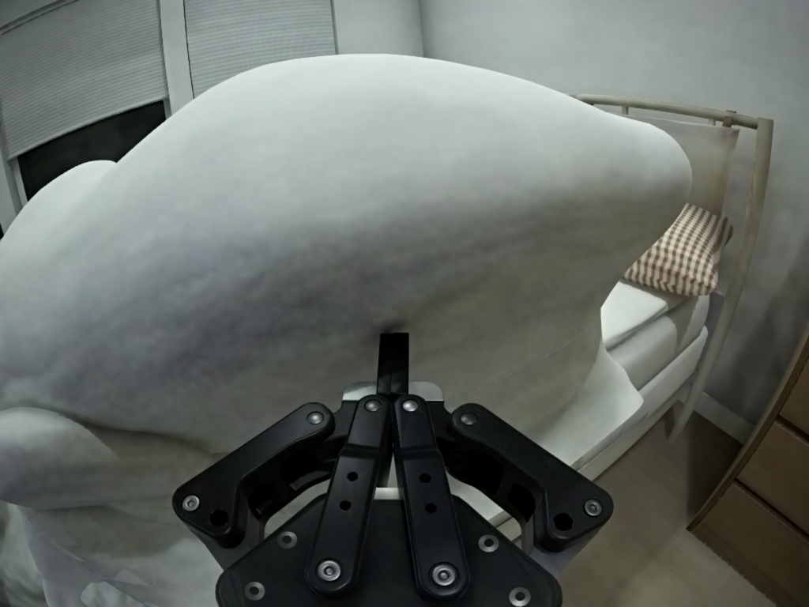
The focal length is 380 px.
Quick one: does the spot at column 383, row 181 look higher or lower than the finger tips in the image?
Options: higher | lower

higher

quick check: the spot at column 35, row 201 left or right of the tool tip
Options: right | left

left

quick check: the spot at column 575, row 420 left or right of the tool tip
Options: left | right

right

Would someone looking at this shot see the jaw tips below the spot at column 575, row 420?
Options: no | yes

no

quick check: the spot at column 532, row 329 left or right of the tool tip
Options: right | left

right

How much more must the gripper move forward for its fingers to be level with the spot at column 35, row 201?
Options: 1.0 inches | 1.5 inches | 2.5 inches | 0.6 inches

0.6 inches

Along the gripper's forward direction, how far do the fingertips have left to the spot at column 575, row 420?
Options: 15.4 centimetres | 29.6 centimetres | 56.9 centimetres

15.4 centimetres

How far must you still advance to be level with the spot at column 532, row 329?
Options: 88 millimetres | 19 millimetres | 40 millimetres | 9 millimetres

88 millimetres

